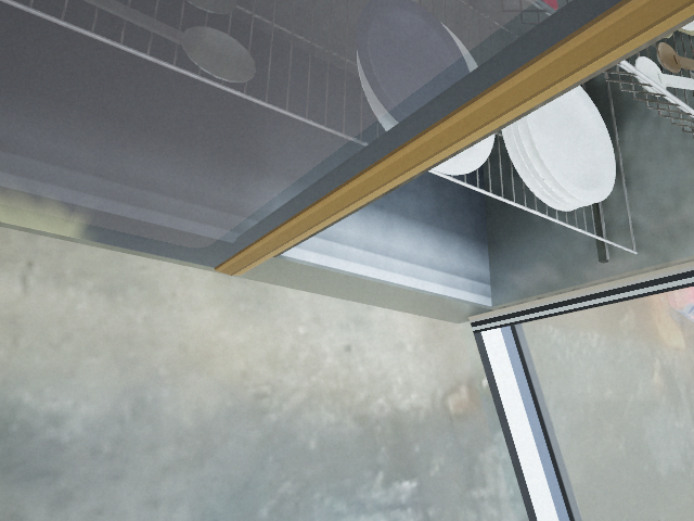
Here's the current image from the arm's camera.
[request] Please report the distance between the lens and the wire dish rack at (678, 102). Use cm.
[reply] The wire dish rack at (678, 102) sits about 53.9 centimetres away.
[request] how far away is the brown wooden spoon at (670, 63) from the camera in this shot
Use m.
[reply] About 0.665 metres from the camera.
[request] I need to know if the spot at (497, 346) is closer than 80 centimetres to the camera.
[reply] no
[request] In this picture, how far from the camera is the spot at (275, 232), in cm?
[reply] Roughly 70.9 centimetres from the viewpoint.
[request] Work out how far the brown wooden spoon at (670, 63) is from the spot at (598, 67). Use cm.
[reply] It's about 34.8 centimetres.
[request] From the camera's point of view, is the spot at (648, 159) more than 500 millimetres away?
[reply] yes
